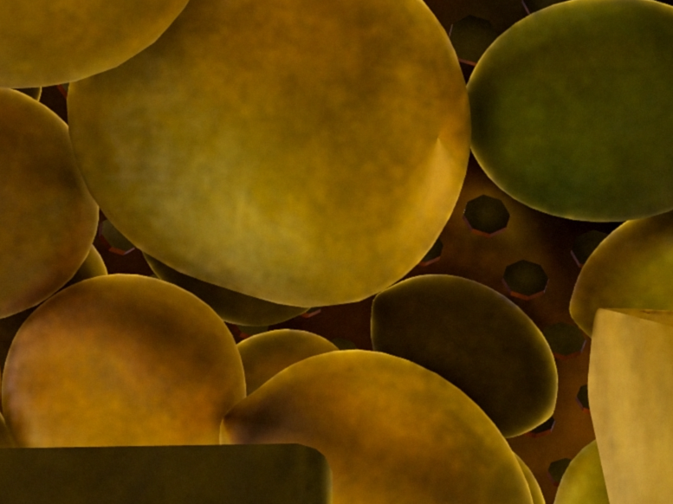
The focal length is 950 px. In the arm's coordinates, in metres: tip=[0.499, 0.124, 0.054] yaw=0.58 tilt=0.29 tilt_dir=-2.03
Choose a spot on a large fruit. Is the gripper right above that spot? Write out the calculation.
Large fruit: at (366, 125)
Going straight down, the gripper lands at: (347, 258)
Offset right in the image ≈ 0.002 m
Offset up in the image ≈ 0.024 m
Image right, in the arm's axes = (cos(yaw), sin(yaw)) = (cos(0.58), sin(0.58)) = (0.836, 0.548)
Image up, in the arm's axes = (-sin(yaw), cos(yaw)) = (-0.548, 0.836)
Move = offset right × image right + offset up × image up = 0.002 × (0.836, 0.548) + 0.024 × (-0.548, 0.836) = (-0.011, 0.021) m
Goal = tip + move = (0.499, 0.124) + (-0.011, 0.021) = (0.488, 0.145) m
Distance to move = √((-0.011)² + 0.021²) = 0.024 m
Lined up (within 0.02 m)? 0.024 ≥ 0.02, so no
